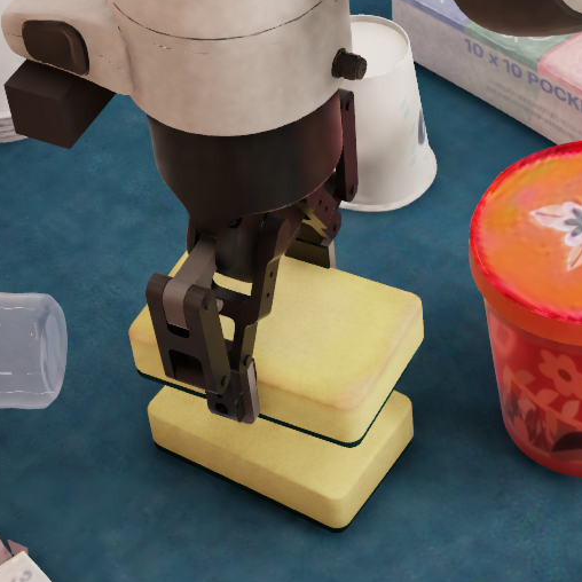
depth from camera for the yellow sponge at pixel column 341, row 367
(1) 14.8 in
(2) 21.8 in
(3) 47.1 in
(4) 32.0 in
=> (4) 32.0 in
I want to know how far point column 100, row 128 is from the camera.
(1) 315.3 in
(2) 43.4 in
(3) 84.1 in
(4) 162.8 in
=> (2) 43.4 in
I want to know how far the yellow sponge at pixel column 341, row 367 is from point column 572, row 549.
(1) 1.7 in
(2) 3.8 in
(3) 5.9 in
(4) 2.5 in
=> (3) 5.9 in
Find which of point column 468, row 407 and point column 434, row 33 lies farther from the camera.
(1) point column 468, row 407
(2) point column 434, row 33
=> (2) point column 434, row 33
Tell me how far it is between point column 390, row 53 and point column 1, row 103.
(1) 96.0 in
(2) 9.1 in
(3) 19.9 in
(4) 43.7 in
=> (2) 9.1 in
